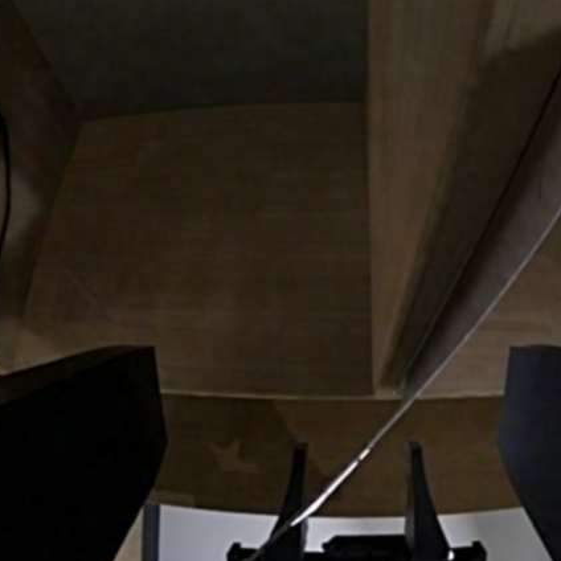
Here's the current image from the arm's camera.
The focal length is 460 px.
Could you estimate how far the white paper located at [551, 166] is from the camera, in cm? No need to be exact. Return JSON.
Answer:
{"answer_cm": 7}
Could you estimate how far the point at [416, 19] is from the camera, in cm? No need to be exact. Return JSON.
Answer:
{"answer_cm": 11}
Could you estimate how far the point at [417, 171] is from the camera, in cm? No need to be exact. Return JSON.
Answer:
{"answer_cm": 12}
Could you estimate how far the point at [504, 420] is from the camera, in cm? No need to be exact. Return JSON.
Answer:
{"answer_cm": 7}
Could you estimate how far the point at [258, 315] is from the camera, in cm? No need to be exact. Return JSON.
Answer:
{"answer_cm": 37}
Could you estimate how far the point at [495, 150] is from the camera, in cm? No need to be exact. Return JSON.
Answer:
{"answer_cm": 8}
